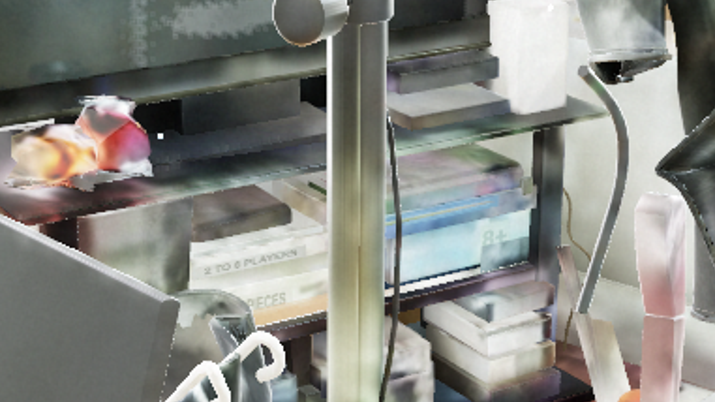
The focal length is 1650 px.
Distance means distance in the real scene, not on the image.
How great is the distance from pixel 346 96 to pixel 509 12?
1867 mm

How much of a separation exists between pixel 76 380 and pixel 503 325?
7.420ft

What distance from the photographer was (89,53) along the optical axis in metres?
2.485

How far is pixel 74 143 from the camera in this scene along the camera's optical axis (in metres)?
2.341

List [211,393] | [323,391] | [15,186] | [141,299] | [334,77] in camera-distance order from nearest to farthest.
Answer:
[141,299]
[334,77]
[211,393]
[15,186]
[323,391]

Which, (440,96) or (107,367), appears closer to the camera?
(107,367)

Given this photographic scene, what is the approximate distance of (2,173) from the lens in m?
2.456

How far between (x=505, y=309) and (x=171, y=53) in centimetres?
72.6

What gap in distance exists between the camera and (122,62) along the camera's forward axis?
2.515 m

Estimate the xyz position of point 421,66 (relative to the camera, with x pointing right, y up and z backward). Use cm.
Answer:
(10.5, 22.0, -270.6)

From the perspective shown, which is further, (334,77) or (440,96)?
(440,96)

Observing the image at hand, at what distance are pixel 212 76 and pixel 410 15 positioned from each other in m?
0.359

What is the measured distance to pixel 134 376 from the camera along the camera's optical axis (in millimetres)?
588

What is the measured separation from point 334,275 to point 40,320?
327 millimetres

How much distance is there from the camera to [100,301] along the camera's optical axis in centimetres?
60.5

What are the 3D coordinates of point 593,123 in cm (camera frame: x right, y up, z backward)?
(44.0, 14.5, -307.9)

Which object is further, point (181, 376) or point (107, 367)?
point (181, 376)

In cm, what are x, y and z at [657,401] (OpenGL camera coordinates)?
(20.2, -13.4, -111.1)

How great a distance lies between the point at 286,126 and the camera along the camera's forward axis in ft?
8.696

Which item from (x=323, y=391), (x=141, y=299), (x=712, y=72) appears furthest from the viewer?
(x=323, y=391)

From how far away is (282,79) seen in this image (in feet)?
8.640

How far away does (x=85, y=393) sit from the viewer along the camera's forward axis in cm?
60.9

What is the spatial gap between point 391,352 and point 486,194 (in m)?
1.832
